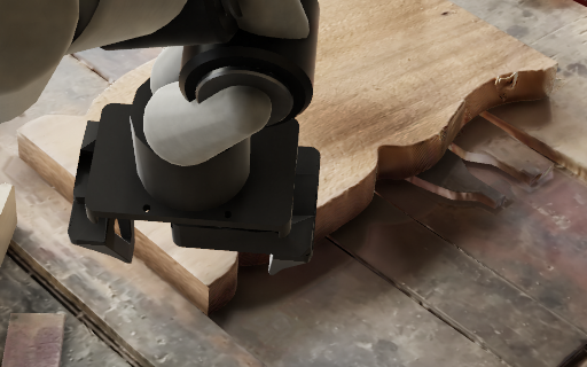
- Depth reading at pixel 352,142?
- Pixel 352,142 sits about 32.6 inches away.
- Check which of pixel 229,0 and pixel 519,306 is farther from the camera.
- It's pixel 519,306.
- Give the depth of pixel 91,197 relative to the camera.
- I'd estimate 25.0 inches.
